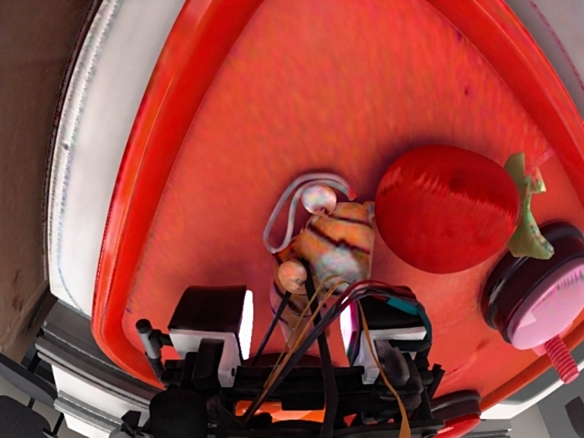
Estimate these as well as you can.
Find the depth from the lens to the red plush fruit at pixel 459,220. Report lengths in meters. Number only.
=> 0.077
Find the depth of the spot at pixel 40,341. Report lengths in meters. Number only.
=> 0.162
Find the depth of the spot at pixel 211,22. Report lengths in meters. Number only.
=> 0.076
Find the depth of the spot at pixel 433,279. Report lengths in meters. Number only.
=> 0.149
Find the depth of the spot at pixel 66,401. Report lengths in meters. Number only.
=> 0.268
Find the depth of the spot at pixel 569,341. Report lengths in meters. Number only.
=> 0.202
